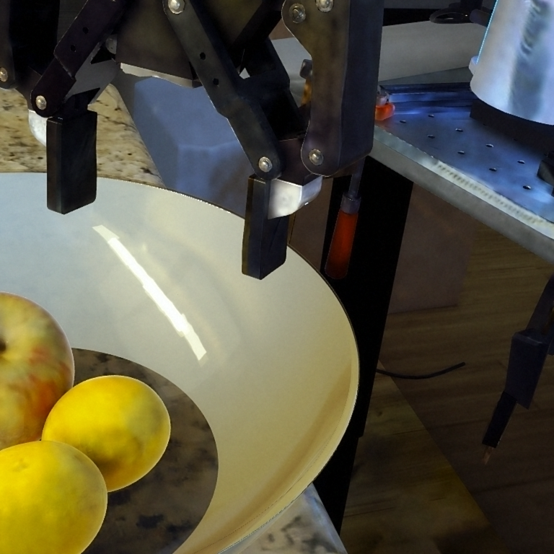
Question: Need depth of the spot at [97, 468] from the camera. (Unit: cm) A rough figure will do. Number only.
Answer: 39

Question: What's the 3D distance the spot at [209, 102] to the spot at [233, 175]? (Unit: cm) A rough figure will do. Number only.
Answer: 25

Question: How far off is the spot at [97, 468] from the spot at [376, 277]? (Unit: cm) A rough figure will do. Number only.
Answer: 68

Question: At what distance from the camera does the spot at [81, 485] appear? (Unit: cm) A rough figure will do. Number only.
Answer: 37

